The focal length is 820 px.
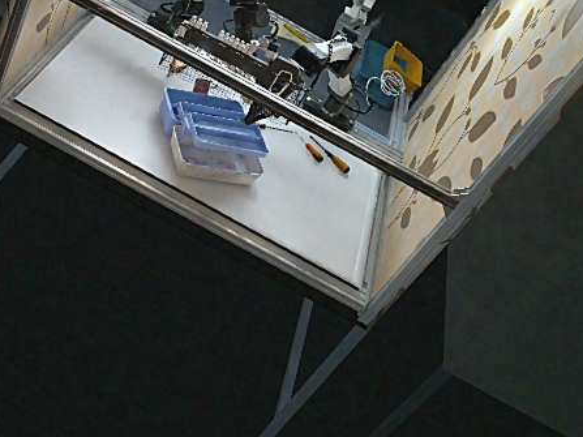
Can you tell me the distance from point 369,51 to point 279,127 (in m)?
0.843

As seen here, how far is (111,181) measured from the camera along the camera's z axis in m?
2.248

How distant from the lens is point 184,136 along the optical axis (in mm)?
2370

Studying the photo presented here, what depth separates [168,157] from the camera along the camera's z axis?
231.9cm

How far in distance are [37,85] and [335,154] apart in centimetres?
101.1

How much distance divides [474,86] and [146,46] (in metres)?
1.056

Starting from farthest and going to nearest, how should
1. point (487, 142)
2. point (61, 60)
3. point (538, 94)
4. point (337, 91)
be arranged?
point (337, 91) > point (61, 60) > point (487, 142) > point (538, 94)

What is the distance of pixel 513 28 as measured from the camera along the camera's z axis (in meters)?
2.486

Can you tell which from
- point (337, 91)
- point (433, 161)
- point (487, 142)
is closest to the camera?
point (487, 142)

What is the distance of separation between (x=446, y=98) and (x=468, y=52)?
7.24 inches

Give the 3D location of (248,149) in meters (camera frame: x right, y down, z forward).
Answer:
(-0.121, -0.195, 2.300)

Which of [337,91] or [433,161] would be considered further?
[337,91]

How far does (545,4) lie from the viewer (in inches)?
91.07

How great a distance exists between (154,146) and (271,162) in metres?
0.402

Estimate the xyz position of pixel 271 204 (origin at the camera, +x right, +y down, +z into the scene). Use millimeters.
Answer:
(-57, -42, 2400)

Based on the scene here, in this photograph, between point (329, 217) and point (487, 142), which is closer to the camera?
point (487, 142)

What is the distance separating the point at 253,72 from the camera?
2106 millimetres

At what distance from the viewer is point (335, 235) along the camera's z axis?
8.019 feet

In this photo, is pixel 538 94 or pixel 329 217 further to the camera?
pixel 329 217

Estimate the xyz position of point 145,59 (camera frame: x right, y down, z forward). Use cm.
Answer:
(-47.2, -51.5, 260.1)

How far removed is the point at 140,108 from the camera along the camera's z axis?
2409mm

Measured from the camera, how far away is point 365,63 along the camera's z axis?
3.327 meters

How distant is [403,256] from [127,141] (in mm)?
848
